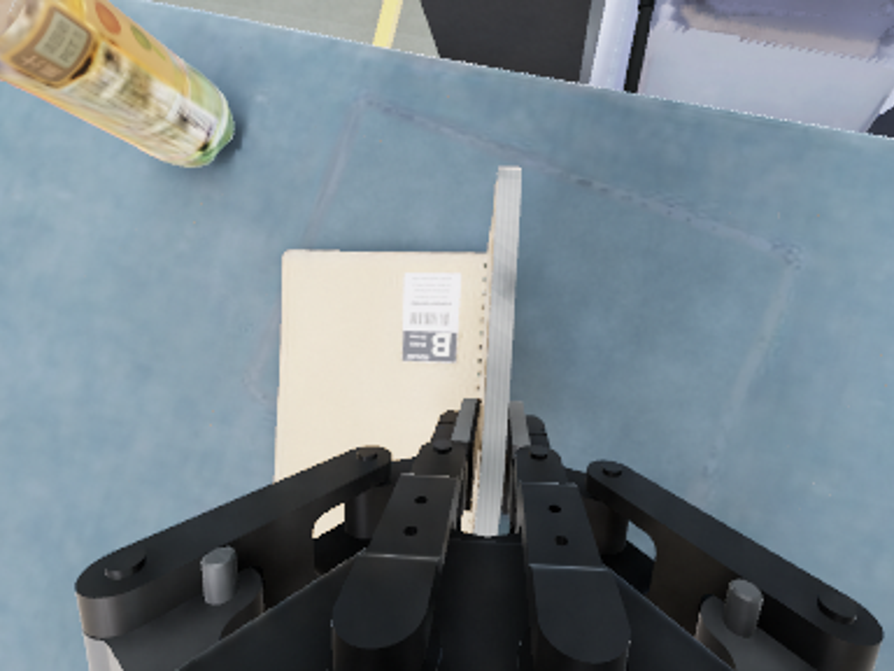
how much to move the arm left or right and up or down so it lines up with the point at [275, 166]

The offset is 15.7 cm left and 11.6 cm up.

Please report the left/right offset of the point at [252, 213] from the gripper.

About 17.3 cm left, I think.

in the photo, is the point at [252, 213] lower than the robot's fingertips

No.

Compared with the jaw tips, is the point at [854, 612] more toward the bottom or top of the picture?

The point at [854, 612] is closer to the bottom edge than the jaw tips.

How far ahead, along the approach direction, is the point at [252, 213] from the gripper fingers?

17.6 cm or so.

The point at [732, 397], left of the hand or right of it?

Confirmed: right.

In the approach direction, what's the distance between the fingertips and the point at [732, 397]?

I'd say 12.0 cm.

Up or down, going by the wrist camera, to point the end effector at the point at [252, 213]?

Move the hand up.

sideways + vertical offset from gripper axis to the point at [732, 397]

The sideways and vertical offset from the gripper's axis to the point at [732, 397] is 15.0 cm right and 3.2 cm down.

